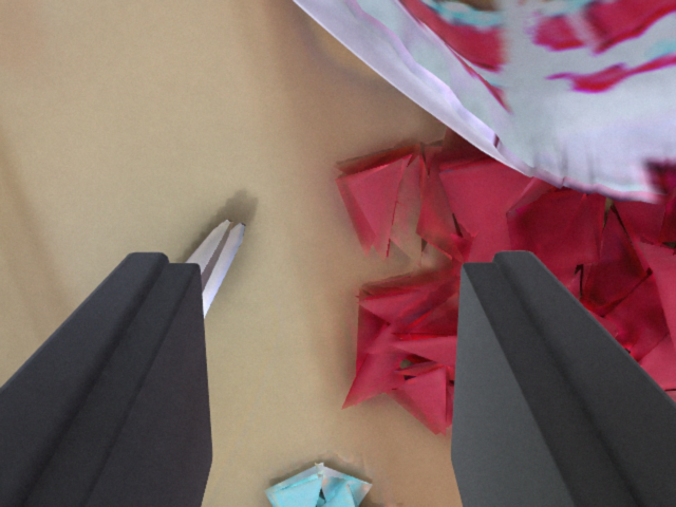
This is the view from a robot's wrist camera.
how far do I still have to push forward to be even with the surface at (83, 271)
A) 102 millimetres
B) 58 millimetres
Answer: A
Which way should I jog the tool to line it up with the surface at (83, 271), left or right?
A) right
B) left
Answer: B
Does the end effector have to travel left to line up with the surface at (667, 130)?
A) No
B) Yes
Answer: A
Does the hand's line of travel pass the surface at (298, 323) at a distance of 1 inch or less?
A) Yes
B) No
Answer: B
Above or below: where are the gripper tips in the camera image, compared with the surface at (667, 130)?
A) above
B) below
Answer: B
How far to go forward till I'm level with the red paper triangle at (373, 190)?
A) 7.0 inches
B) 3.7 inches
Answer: B
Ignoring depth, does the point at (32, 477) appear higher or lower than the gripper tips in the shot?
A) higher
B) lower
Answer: B
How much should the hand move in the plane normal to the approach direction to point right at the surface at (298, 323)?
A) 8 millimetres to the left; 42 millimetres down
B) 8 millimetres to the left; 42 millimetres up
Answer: A
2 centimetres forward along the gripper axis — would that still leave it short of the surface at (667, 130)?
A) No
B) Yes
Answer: B
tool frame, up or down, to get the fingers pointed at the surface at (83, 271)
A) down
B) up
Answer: A
